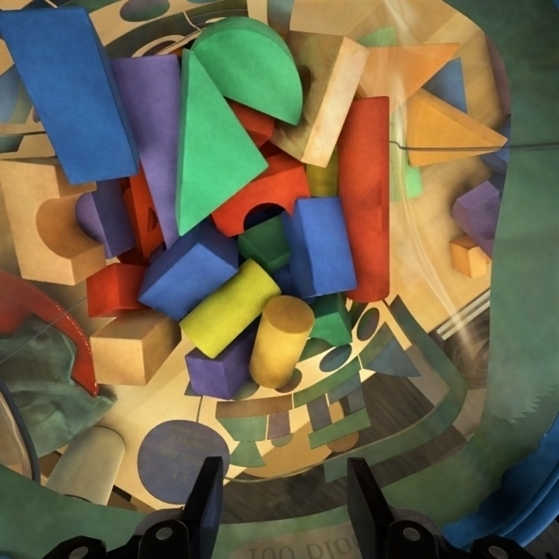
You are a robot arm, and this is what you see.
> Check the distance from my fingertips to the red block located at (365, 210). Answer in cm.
around 18.2 cm
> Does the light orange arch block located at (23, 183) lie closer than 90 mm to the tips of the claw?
no
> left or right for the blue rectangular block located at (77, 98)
left
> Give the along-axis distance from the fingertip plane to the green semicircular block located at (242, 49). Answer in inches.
around 2.6 in
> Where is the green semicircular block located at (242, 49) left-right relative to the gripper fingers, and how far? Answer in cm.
2.4 cm left
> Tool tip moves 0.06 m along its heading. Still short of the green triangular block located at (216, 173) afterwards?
yes
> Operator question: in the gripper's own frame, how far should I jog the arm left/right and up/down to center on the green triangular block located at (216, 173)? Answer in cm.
4.0 cm left and 14.1 cm up
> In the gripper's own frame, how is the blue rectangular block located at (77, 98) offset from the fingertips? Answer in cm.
9.9 cm left, 16.4 cm up and 3.1 cm forward
